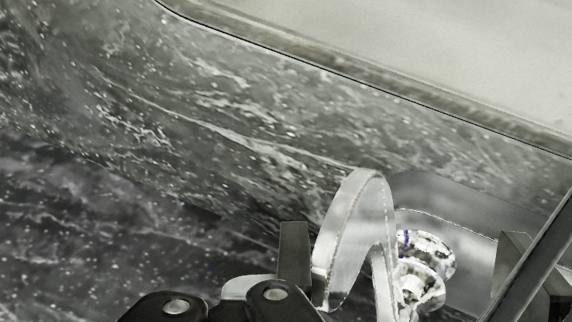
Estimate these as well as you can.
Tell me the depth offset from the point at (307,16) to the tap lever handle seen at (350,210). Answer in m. -0.116m
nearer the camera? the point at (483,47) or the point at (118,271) The point at (483,47)
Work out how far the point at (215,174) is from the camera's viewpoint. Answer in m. 0.313m
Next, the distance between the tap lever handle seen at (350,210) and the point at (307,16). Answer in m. 0.137m
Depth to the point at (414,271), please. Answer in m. 0.238m
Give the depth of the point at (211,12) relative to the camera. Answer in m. 0.255m
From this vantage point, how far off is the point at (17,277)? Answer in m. 0.296m
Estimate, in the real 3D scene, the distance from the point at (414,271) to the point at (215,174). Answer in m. 0.118m
